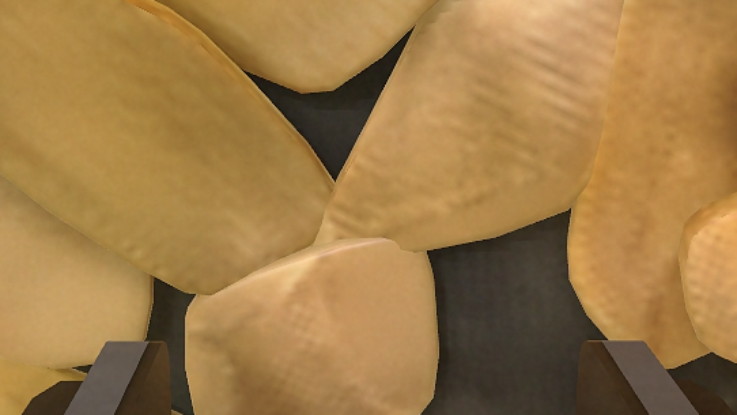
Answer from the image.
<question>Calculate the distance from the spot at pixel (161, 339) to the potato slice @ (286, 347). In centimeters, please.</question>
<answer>About 2.4 centimeters.</answer>
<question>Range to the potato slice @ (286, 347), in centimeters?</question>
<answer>About 16.6 centimeters.</answer>
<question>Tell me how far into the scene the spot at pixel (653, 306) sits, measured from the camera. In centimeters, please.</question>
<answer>About 15.8 centimeters.</answer>
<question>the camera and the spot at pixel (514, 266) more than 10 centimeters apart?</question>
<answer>Yes.</answer>
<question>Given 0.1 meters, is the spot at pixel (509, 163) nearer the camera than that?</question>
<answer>No.</answer>
